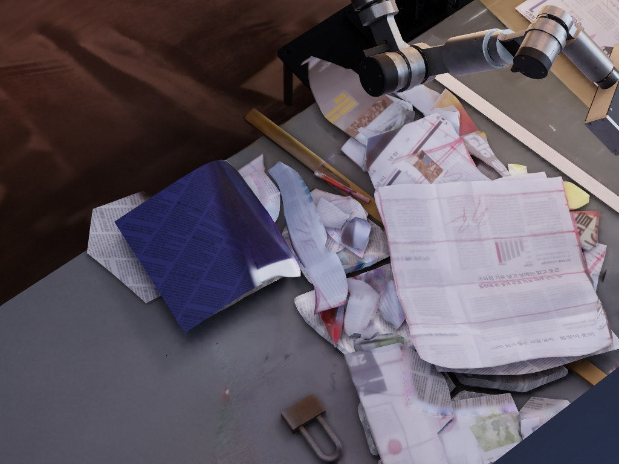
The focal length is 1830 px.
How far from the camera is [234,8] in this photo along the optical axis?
4.254 m

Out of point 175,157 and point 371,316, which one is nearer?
point 371,316

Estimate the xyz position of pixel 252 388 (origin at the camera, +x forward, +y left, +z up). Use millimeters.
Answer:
(2783, 87, -239)

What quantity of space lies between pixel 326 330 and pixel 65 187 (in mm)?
1340

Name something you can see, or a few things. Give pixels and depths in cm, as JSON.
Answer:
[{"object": "brown metal block", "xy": [300, 415], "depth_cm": 274.1}]

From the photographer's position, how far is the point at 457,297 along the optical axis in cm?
281.4

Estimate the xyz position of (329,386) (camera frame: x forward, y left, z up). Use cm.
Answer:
(278.5, -3.1, -23.5)

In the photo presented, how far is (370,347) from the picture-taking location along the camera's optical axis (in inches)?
109.67

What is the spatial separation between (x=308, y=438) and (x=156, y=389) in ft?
0.813

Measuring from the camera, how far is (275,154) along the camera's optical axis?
299.1cm

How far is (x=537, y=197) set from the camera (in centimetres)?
292.6

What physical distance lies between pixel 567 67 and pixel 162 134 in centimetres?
126.1

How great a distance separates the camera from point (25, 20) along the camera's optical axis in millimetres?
4234

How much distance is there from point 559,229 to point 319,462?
1.789 feet

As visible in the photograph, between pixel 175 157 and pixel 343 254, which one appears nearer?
pixel 343 254

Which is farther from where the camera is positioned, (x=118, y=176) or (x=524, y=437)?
(x=118, y=176)

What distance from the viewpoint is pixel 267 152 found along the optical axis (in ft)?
9.819

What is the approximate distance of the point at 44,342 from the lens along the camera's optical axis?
9.254ft
